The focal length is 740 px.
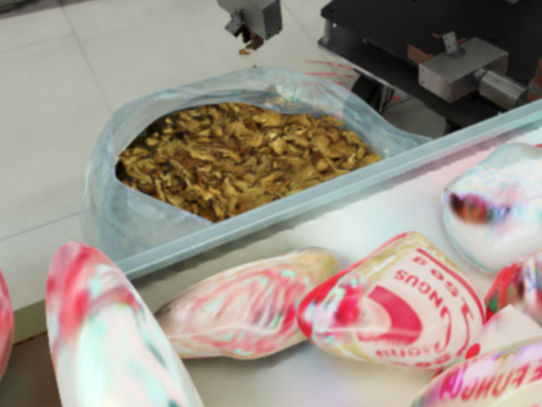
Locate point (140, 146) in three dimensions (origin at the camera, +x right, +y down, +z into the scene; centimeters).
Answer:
(-22.8, -10.2, 132.5)

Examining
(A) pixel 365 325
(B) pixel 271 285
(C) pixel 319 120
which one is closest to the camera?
(A) pixel 365 325

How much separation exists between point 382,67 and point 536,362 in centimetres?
115.7

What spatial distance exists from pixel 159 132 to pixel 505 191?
789 millimetres

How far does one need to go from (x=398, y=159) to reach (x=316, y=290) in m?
0.196

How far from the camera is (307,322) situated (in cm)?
64.8

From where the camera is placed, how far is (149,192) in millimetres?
1327

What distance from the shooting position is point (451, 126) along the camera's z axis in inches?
65.70

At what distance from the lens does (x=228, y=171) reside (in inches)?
50.61

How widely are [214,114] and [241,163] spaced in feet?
0.388

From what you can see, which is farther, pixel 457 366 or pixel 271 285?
pixel 271 285

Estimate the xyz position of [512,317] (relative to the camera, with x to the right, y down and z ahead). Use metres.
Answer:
(0.216, 0.102, 0.663)

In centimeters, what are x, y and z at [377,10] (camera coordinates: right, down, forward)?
(23.2, -42.0, 158.6)

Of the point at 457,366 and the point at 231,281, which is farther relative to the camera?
the point at 231,281

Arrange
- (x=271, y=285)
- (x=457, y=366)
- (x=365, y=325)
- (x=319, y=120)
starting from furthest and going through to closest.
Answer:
(x=319, y=120) → (x=271, y=285) → (x=365, y=325) → (x=457, y=366)

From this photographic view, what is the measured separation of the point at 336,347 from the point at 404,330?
0.060m

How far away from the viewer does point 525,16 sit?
1.592m

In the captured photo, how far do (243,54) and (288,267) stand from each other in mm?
1422

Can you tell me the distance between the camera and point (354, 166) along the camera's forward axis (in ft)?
4.446

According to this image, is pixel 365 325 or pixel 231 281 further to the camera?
pixel 231 281

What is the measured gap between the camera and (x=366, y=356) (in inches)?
25.00

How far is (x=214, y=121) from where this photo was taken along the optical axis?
4.593 feet

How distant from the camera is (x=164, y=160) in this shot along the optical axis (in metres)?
1.350
